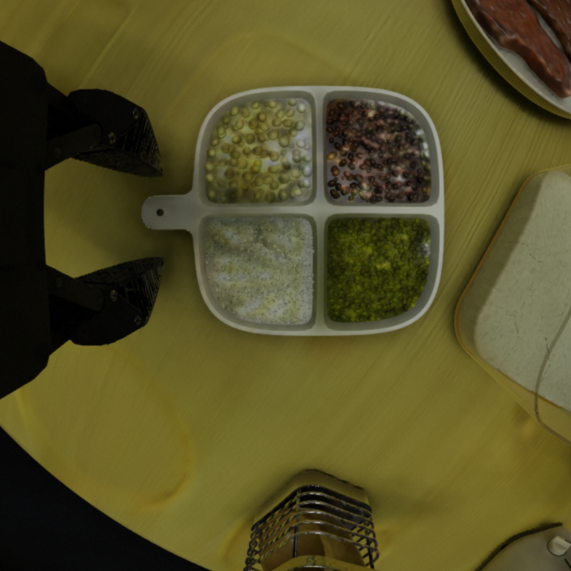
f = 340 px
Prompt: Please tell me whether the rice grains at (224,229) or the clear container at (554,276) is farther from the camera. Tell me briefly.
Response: Farther: the rice grains

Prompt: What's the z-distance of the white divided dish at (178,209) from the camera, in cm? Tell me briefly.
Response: Depth: 21 centimeters.

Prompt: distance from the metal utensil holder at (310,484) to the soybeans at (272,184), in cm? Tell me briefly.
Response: Close to 23 centimeters.

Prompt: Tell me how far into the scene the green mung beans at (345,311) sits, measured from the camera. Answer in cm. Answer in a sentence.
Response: I'd estimate 22 centimeters.

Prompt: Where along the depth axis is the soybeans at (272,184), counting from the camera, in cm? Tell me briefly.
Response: About 21 centimeters.

